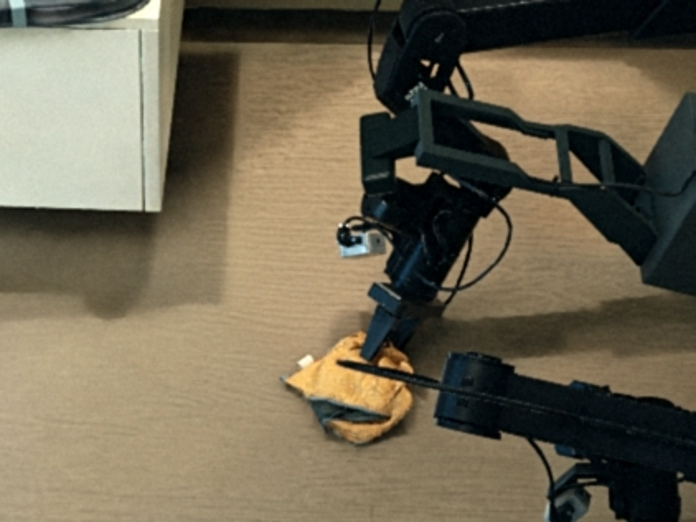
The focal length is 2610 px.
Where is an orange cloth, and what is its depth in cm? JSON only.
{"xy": [360, 427], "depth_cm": 291.0}
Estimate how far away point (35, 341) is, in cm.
303.2
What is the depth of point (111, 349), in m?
3.021
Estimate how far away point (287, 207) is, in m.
3.162
